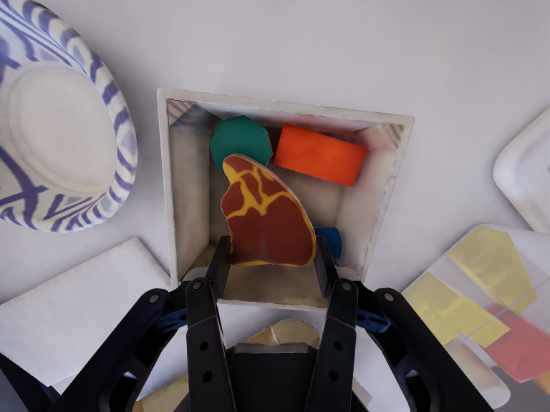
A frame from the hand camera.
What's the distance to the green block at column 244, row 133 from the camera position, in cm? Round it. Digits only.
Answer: 11
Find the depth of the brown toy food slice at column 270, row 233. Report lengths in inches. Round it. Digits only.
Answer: 5
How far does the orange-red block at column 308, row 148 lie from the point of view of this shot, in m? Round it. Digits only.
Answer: 0.12
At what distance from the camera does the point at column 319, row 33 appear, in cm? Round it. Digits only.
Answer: 13
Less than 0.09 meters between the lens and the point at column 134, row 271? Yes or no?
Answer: No
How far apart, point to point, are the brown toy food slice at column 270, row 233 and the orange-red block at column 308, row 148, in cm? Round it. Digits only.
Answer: 6
